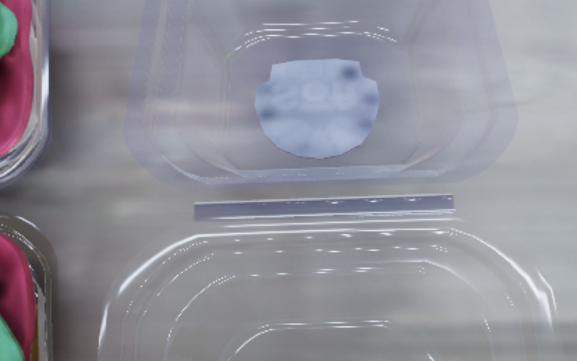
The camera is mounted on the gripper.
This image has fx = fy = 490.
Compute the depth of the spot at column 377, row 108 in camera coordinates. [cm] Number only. 13.1
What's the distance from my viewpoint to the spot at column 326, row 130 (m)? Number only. 0.129
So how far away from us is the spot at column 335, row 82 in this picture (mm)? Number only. 136
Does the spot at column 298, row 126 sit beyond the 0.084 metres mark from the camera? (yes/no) yes
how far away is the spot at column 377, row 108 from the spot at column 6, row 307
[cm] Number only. 12.0
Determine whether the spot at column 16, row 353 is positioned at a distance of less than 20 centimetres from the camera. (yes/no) yes
